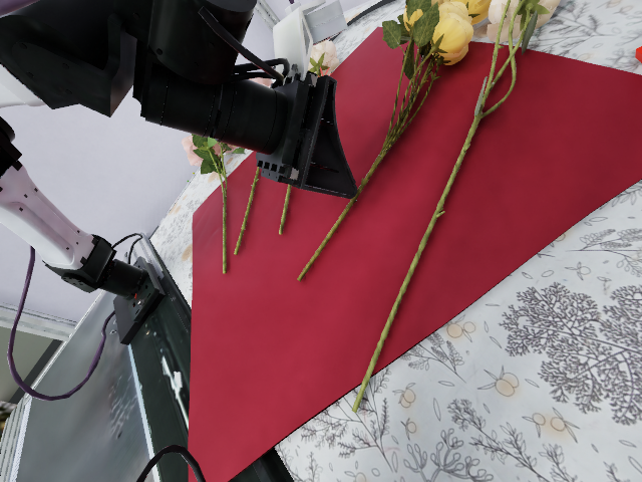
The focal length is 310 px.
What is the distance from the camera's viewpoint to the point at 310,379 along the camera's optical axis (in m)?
0.294

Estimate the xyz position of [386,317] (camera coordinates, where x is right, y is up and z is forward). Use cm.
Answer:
(5.8, -6.8, 27.5)

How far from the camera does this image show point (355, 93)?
506mm

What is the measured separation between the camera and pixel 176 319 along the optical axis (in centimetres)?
51.7

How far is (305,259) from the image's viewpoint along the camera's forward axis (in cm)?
38.3

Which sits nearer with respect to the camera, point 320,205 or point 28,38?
point 28,38

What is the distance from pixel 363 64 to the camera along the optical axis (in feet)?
1.762

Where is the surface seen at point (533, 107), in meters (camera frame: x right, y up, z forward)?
(0.196, 0.123, 0.286)

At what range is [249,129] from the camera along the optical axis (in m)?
0.259

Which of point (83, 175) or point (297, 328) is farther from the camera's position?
point (83, 175)

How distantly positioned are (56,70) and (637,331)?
0.389 meters

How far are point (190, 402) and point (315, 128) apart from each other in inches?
14.01

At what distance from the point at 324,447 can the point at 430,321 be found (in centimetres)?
13.6

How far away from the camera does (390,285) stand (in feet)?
0.945

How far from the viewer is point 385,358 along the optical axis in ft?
0.844

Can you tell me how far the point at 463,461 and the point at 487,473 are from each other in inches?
0.53
